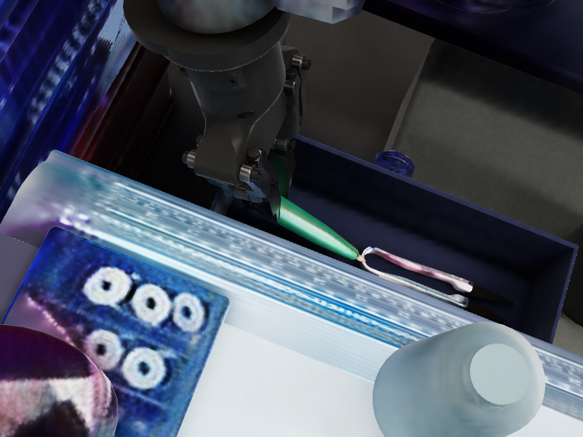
distance from camera to the pale thread cone at (449, 392)?
Options: 13.1 inches | 6.8 inches
-> 13.1 inches
Would the thread snips at (467, 284) be more than 10 inches from the camera in this shot?
Options: Yes | No
-> Yes
Let me know the depth of the spot at (387, 381).
Options: 15.8 inches | 31.5 inches | 62.9 inches | 7.9 inches
-> 15.8 inches
From where this photo was taken, how far away is the spot at (490, 61)?
Options: 41.0 inches | 89.3 inches
-> 41.0 inches
Please estimate how far the spot at (490, 61) lies from the thread snips at (467, 284).
Options: 14.4 inches | 21.8 inches | 33.0 inches | 9.5 inches
-> 21.8 inches
